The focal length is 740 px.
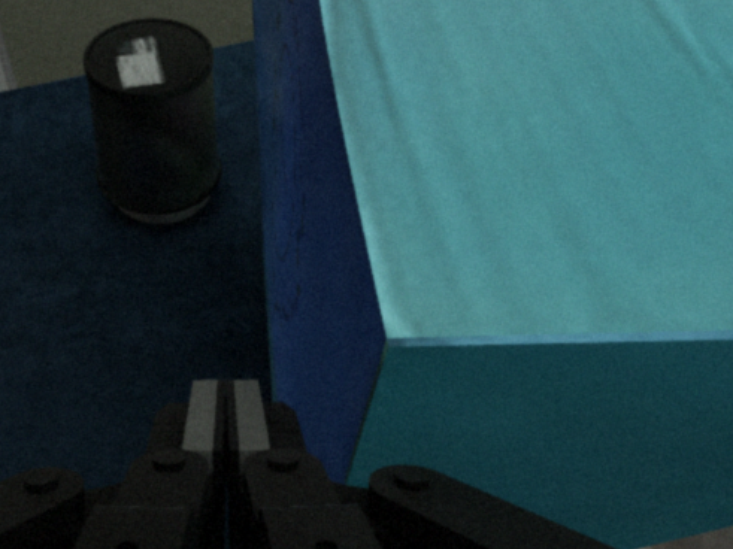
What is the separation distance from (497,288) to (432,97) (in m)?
0.040

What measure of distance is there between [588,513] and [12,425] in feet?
1.150

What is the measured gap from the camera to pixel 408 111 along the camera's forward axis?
131 millimetres

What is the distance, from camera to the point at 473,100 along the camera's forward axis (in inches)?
5.26

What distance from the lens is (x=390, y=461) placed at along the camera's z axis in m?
0.132

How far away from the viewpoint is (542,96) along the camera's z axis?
0.135 metres

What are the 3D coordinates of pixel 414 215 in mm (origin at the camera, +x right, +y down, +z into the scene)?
(7, -9, 117)

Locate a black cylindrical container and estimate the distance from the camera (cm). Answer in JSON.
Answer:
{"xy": [141, 166], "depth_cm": 46.1}

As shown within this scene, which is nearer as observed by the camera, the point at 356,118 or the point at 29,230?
the point at 356,118

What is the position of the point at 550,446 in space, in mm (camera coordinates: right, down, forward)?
(30, 29, 130)

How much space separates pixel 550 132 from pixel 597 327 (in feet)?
0.122

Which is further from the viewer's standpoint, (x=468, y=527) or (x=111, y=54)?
(x=111, y=54)

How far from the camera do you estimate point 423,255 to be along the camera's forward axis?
0.112 meters

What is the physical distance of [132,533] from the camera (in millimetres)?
79

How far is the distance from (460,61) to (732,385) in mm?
68

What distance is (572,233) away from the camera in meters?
0.118

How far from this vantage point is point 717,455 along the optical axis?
0.136m
